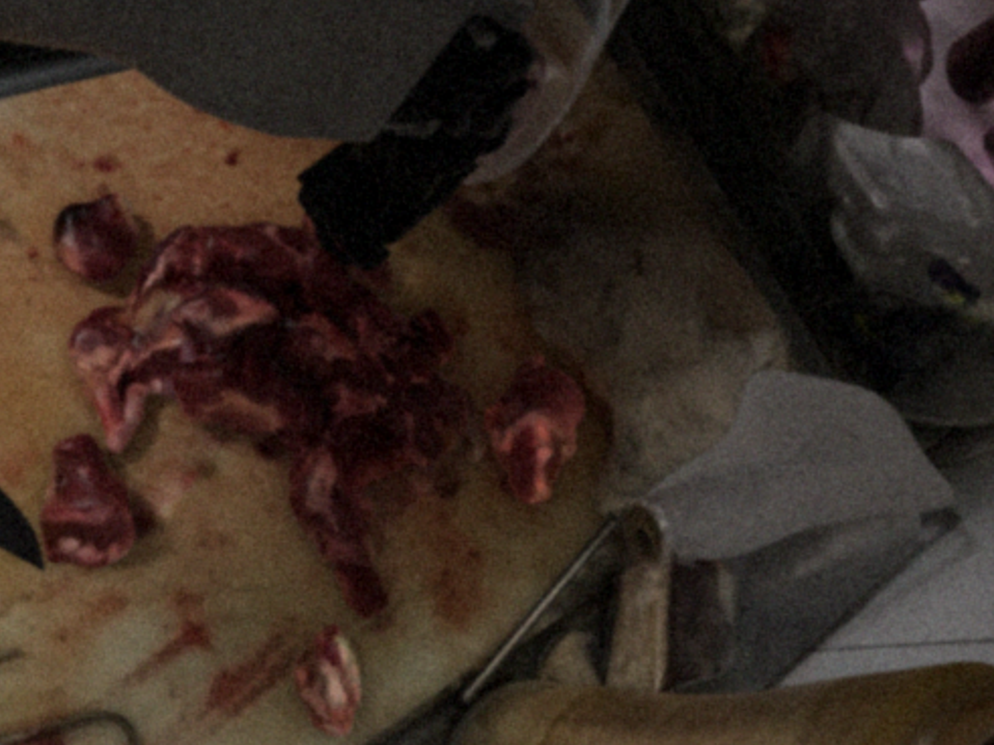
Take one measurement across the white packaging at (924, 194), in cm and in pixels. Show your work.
True size ≈ 17.5 cm
Edge pixels: (900, 293), (938, 137)
Size in pixels = sqrt((938 - 900)^2 + (293 - 137)^2) = 161 px
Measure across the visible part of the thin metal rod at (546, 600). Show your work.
True size ≈ 16.5 cm
Edge pixels: (463, 700), (613, 522)
Size in pixels = sqrt((613 - 463)^2 + (700 - 522)^2) = 233 px
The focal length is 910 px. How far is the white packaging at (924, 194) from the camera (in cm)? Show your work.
Distance = focal length * true size / size in pixels = 910 * 17.5 / 161 = 98.9 cm
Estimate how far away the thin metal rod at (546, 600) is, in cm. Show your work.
Distance = focal length * true size / size in pixels = 910 * 16.5 / 233 = 64.4 cm
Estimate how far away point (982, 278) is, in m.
0.925
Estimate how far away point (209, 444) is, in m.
0.583
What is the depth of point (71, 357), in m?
0.555
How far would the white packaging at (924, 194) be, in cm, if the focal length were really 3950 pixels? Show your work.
Distance = focal length * true size / size in pixels = 3950 * 17.5 / 161 = 429.3 cm
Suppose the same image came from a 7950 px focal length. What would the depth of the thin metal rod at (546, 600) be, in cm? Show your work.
Distance = focal length * true size / size in pixels = 7950 * 16.5 / 233 = 563.0 cm
